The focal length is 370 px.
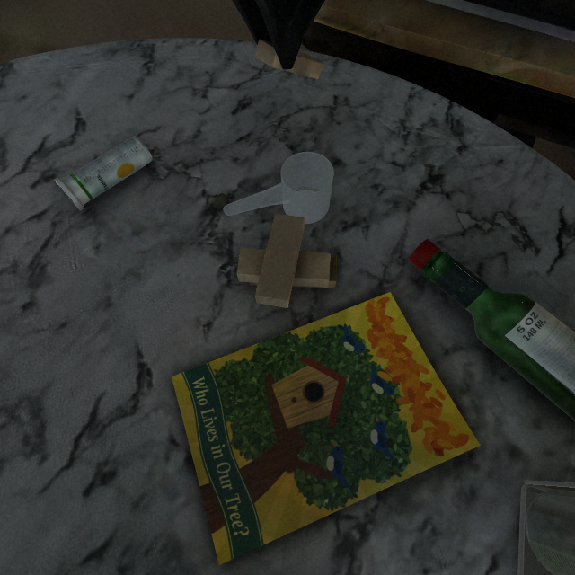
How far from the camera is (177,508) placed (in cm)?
26.3

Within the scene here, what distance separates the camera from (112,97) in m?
0.43

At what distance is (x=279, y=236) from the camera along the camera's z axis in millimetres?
297

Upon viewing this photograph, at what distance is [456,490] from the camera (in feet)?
0.87

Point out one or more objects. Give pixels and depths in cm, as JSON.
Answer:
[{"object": "green bottle", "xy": [552, 370], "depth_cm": 25.6}, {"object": "small white cylinder", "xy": [109, 175], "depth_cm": 35.5}, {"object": "wooden block", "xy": [305, 62], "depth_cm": 36.2}, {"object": "translucent plastic scoop", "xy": [305, 170], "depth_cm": 35.0}, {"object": "yellow book", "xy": [366, 408], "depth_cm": 27.8}]

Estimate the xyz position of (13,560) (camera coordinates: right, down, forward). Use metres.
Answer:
(-0.185, 0.185, 0.253)

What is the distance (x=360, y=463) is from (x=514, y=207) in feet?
0.91

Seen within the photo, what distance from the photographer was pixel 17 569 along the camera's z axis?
0.25m

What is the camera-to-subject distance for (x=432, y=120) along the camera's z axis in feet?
1.33

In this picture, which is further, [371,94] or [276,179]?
[371,94]

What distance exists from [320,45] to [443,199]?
0.40 meters

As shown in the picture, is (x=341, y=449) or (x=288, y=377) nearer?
(x=341, y=449)

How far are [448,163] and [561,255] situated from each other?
136 millimetres

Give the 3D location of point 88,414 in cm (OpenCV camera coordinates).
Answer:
(-15.5, 9.9, 29.0)

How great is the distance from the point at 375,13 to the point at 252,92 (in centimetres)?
25.3

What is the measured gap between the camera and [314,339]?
0.989 ft

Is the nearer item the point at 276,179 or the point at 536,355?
the point at 536,355

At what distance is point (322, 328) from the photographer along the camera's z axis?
305 millimetres
